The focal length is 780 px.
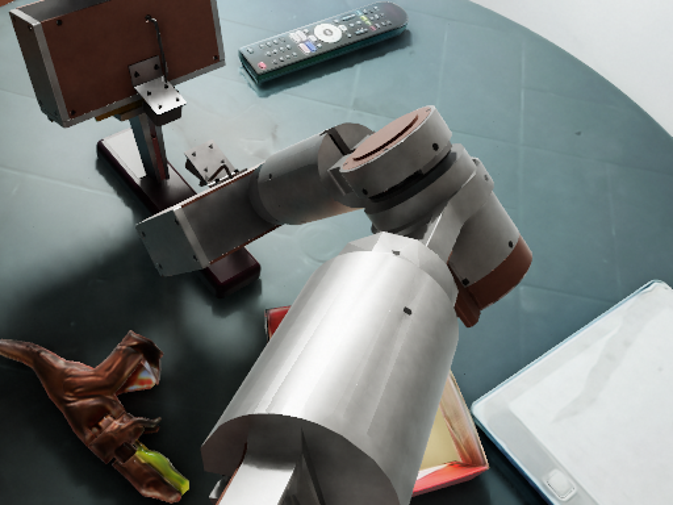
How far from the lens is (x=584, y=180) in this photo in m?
0.835

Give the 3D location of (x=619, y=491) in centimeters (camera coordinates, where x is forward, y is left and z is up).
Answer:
(60.4, -21.9, -18.5)

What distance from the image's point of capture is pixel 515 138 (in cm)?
85.5

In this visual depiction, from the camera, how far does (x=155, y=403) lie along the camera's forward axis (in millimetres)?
597

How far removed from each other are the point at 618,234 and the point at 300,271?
1.105 feet

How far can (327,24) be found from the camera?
878 mm

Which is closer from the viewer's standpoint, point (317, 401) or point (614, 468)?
point (317, 401)

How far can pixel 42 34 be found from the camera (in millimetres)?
555

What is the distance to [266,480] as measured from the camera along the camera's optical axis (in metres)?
0.238

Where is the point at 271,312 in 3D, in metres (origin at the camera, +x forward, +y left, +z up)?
(0.635, 0.053, -0.049)

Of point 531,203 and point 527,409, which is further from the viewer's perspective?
point 531,203

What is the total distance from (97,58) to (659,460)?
1.775 ft

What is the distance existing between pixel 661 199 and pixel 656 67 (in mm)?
181

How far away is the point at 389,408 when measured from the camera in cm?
26.2

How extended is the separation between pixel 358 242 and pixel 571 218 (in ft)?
1.634

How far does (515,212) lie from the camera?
2.586 ft

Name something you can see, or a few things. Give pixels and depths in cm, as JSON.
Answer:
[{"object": "brown toy dinosaur", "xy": [84, 393], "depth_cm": 56.1}, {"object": "remote control", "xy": [351, 26], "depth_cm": 88.5}]
